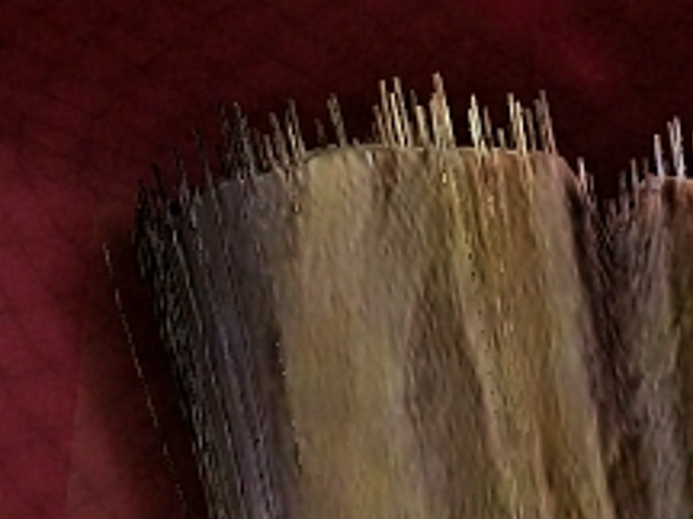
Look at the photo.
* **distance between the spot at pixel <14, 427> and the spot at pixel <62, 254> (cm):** 3.2
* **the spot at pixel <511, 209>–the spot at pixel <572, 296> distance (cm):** 1.7
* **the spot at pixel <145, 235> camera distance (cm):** 38.8
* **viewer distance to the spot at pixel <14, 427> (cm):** 38.6
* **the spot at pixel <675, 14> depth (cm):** 38.0
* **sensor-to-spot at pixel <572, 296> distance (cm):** 36.6
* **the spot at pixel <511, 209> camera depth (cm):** 37.2
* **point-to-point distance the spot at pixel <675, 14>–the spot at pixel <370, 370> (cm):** 7.7
